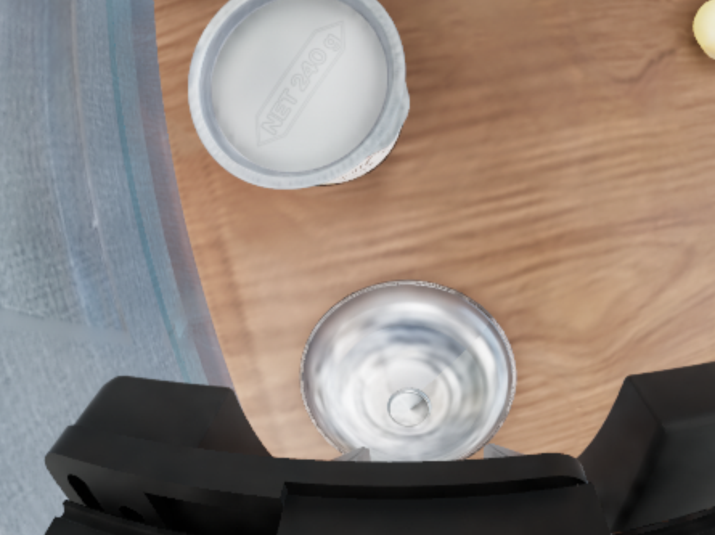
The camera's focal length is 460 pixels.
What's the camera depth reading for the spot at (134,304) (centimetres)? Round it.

40 cm, roughly.

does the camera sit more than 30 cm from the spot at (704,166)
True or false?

false

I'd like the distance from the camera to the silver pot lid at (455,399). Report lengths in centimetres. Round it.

Estimated at 18 cm.

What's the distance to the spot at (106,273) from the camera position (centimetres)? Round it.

Depth: 37 cm.

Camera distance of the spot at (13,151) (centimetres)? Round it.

I'd estimate 27 cm.

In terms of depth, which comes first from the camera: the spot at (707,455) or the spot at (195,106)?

The spot at (707,455) sits closer.

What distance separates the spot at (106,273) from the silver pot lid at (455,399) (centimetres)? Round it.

Roughly 32 cm in a straight line.

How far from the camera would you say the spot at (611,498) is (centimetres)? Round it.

Depth: 5 cm.

